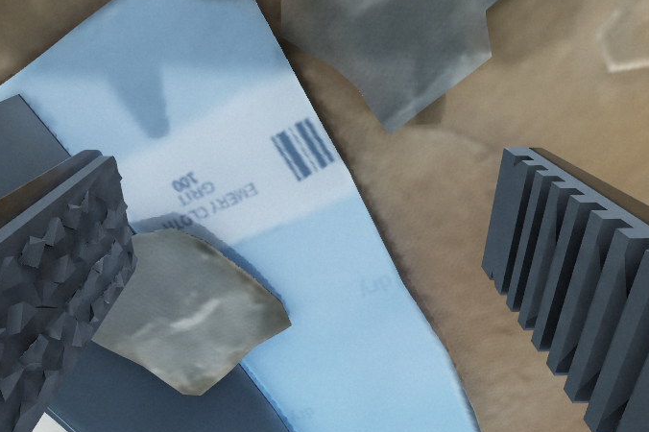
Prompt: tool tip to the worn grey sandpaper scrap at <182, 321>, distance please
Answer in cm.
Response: 7.7 cm

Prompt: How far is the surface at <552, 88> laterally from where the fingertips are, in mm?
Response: Right: 66 mm

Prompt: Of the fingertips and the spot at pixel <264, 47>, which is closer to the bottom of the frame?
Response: The fingertips

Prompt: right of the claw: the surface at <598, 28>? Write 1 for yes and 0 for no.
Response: 1

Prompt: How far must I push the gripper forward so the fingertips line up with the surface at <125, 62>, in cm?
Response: 3.7 cm

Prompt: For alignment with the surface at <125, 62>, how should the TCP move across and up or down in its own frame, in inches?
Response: Left: 1.8 in, up: 0.8 in

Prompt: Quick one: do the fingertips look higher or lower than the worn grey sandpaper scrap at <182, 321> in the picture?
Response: Higher

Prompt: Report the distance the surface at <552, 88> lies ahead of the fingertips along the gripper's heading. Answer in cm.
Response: 4.5 cm

